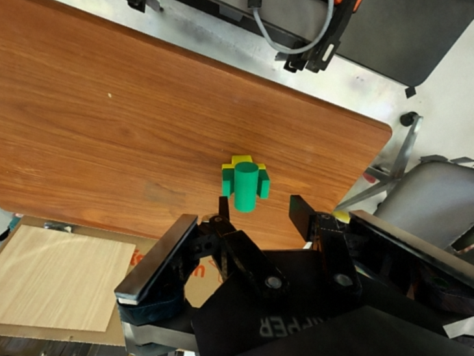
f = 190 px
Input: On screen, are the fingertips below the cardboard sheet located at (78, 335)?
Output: No
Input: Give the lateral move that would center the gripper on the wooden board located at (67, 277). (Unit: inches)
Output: 12.5in left
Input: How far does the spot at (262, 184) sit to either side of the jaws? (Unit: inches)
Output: 0.8in right
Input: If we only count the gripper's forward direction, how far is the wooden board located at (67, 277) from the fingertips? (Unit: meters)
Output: 0.136m
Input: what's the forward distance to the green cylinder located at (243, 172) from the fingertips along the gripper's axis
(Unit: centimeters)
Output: 6.0cm
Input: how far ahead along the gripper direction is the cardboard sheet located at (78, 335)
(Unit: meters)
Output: 0.077m
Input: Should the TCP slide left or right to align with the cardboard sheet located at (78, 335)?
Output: Left
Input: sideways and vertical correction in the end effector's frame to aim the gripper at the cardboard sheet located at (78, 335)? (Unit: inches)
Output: 10.8in left and 10.9in down
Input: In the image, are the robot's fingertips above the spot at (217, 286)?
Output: Yes
